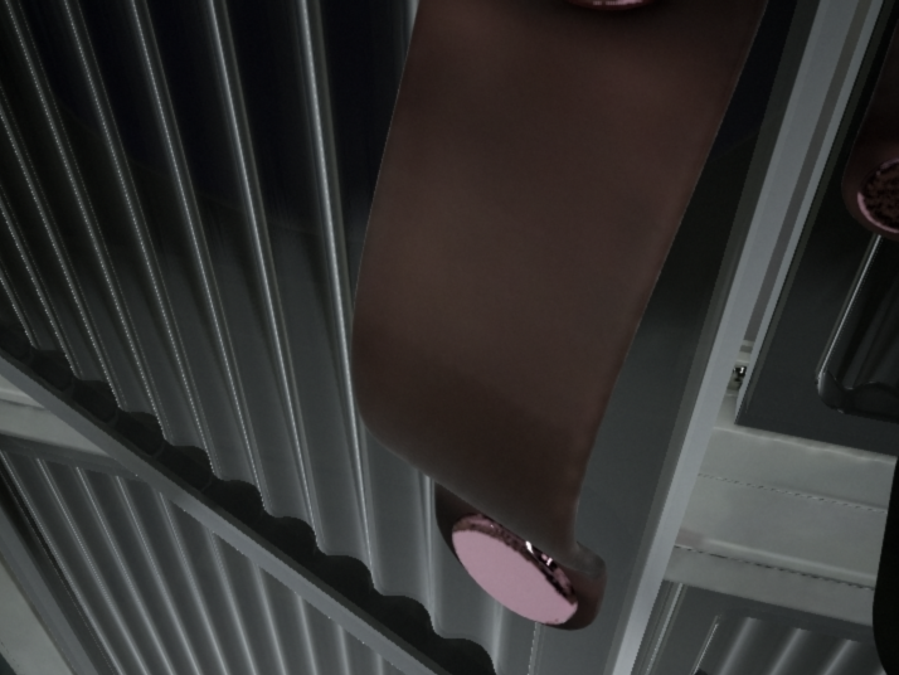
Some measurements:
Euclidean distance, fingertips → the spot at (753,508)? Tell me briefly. About 137 millimeters.
